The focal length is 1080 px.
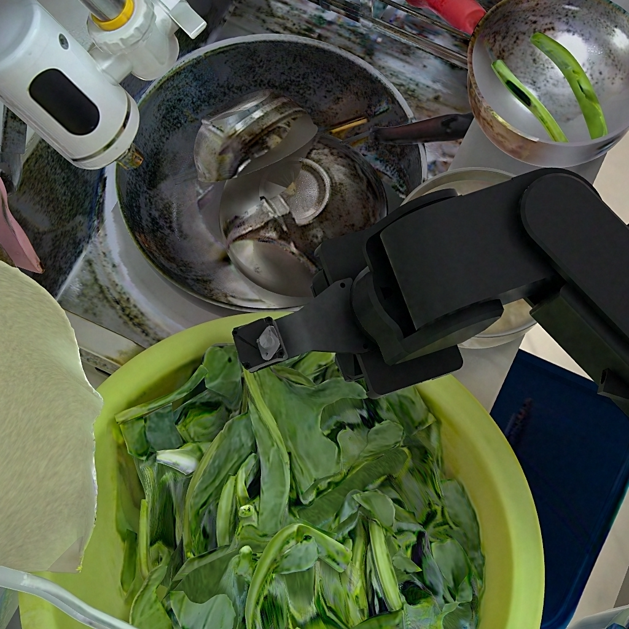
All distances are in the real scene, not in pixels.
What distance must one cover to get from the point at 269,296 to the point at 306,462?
417 mm

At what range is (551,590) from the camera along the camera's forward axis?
893 millimetres

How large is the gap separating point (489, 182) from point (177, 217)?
390 mm

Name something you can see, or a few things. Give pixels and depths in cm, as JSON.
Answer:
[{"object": "green leaf", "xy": [379, 508], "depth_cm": 71.3}, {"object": "green stalk", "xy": [252, 386], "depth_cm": 70.3}, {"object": "dark utensil handle", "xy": [451, 122], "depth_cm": 104.6}]

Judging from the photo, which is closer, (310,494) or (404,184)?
(310,494)

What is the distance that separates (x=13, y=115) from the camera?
874mm

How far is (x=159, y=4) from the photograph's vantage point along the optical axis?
721mm

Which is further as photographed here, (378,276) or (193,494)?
(193,494)

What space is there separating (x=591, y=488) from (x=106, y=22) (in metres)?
0.546

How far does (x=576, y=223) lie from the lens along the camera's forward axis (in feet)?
1.856

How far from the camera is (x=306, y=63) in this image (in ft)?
3.769

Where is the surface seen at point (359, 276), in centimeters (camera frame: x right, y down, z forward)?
(2.7, -2.3, 66.1)

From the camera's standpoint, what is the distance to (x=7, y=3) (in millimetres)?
680

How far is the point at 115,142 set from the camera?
74.2cm

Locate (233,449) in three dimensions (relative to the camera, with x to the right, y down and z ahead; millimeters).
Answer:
(-53, 89, 712)

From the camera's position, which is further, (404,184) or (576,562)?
(404,184)

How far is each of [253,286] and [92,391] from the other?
1.982 ft

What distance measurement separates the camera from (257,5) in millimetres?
1249
